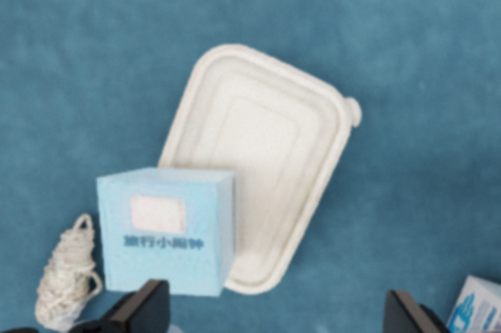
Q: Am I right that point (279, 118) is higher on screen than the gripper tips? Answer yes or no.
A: Yes
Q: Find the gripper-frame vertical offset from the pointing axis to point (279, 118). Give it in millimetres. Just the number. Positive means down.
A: -80
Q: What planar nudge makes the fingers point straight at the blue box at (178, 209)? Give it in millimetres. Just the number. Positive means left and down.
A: [60, -24]
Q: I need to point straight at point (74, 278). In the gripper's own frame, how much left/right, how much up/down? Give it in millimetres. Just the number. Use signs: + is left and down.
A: [198, 65]
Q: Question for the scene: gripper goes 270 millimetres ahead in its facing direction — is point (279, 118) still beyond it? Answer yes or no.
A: No
